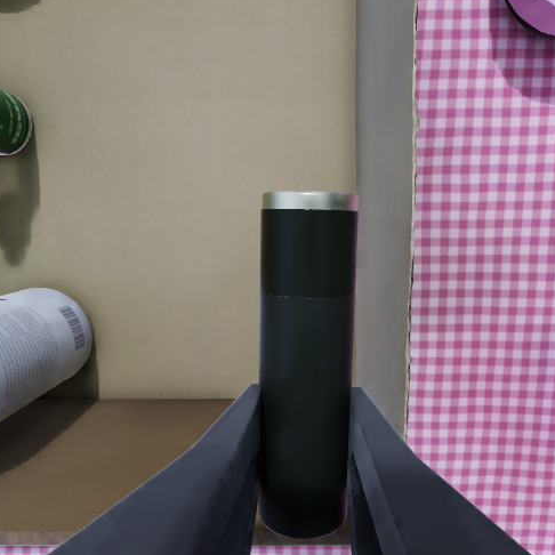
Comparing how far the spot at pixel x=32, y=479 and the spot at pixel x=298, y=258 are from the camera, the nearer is the spot at pixel x=298, y=258.
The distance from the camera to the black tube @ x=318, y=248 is 3.7 inches.
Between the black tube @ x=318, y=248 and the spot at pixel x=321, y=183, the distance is 5.7 inches.
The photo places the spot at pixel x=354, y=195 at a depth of 3.8 inches.
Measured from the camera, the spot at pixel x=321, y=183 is 9.1 inches away.
